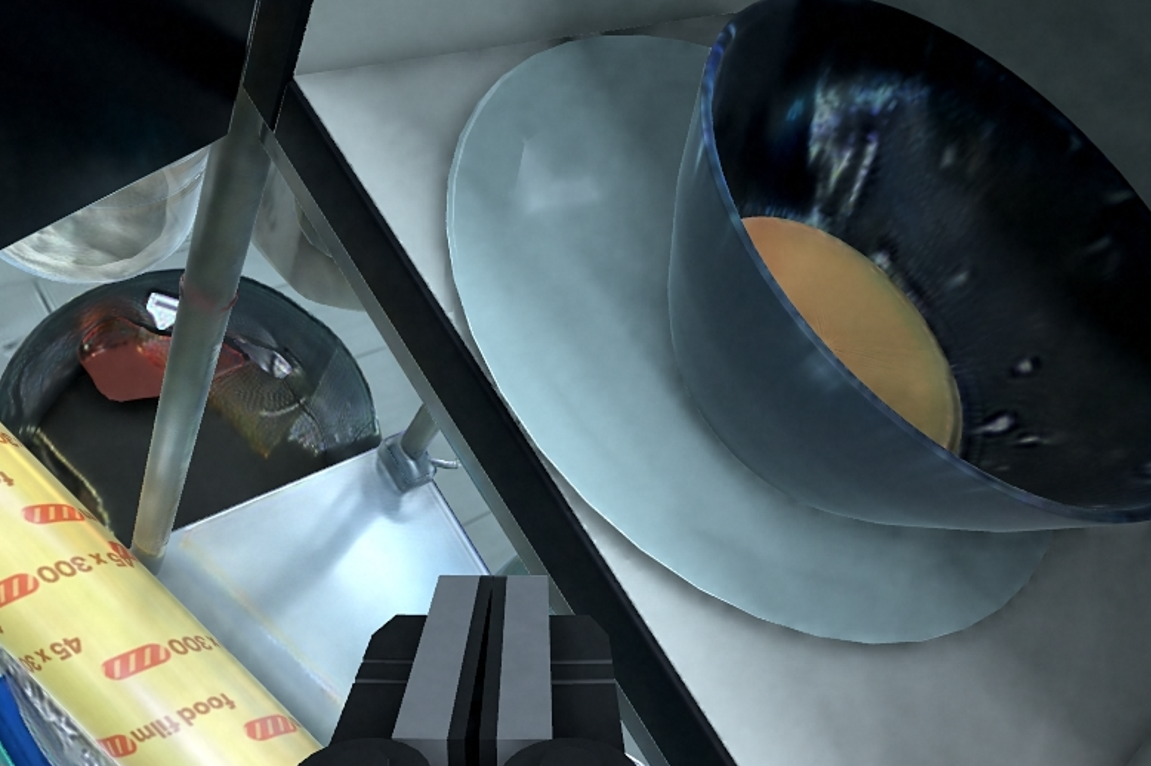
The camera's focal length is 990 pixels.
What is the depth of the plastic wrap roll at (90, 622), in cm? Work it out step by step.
Physical span ≈ 12.9 cm
Endpoints: (13, 700), (145, 568)
Span in the image = sqrt((145 - 13)^2 + (700 - 568)^2) = 187 px
Distance from the camera = focal length * physical span / span in the image = 990 * 12.9 / 187 = 68.3 cm
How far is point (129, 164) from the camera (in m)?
0.281
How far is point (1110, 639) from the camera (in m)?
0.329
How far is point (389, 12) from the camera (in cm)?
30.2
